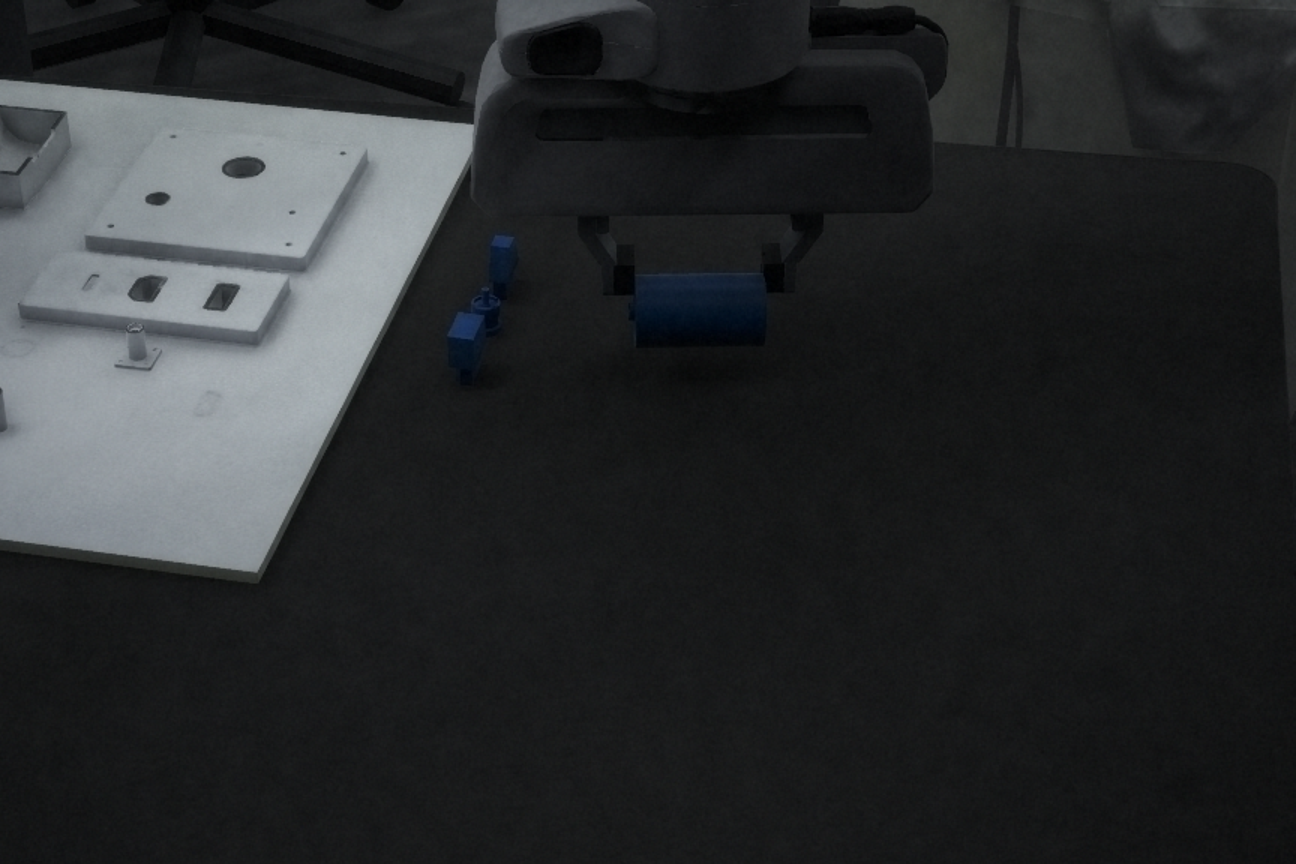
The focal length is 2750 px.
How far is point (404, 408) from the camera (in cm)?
122.3
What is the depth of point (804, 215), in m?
1.20
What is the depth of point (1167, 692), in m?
1.06
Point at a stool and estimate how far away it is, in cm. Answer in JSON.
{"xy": [290, 38], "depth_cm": 291.6}
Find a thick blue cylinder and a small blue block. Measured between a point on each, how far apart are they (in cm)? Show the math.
Thick blue cylinder: pixel (689, 299), depth ~ 121.2 cm
Small blue block: pixel (503, 251), depth ~ 128.4 cm
Gap in the image plane ~ 8.7 cm
Depth gap = 128.4 - 121.2 = 7.2 cm
Total distance = sqrt(gap in the image plane**2 + depth gap**2) = sqrt(8.7**2 + 7.2**2) = 11.3 cm
